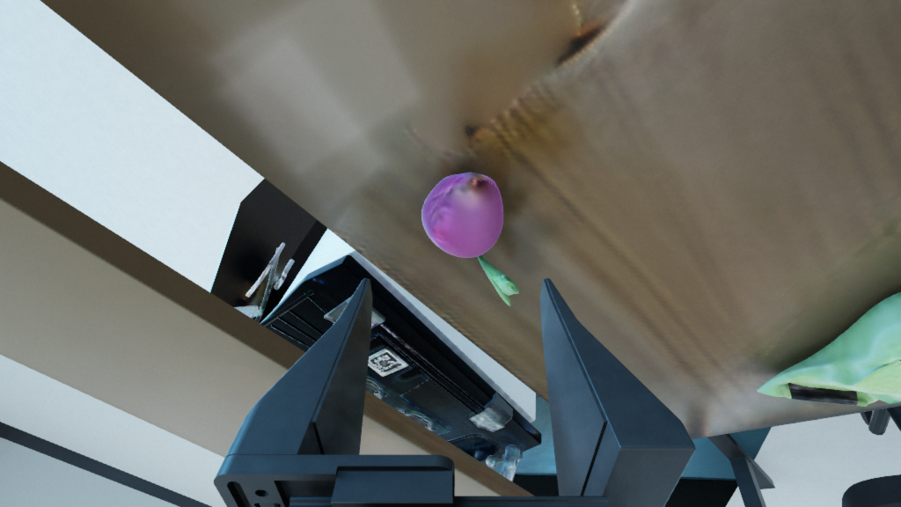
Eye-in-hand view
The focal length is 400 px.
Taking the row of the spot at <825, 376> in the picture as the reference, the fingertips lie above it.
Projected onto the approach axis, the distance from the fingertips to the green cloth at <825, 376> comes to 5cm.
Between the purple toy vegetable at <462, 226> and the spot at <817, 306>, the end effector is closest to the purple toy vegetable at <462, 226>.
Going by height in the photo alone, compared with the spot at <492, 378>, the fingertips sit higher.
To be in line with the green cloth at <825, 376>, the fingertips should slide 26cm right.
